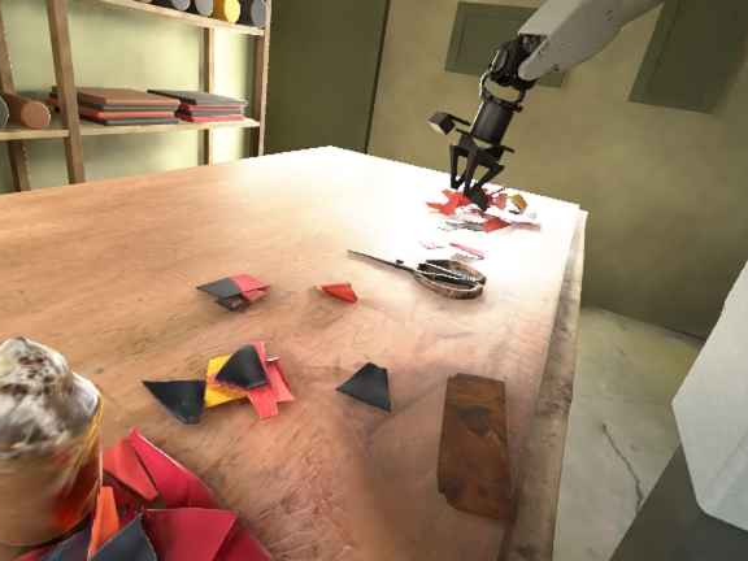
the brown block grasp width (millimetres): 63
farthest of the scissors and the tan cylinder: scissors
nearer to lens (the red scrap seen at (131, 472) / the brown block): red scrap
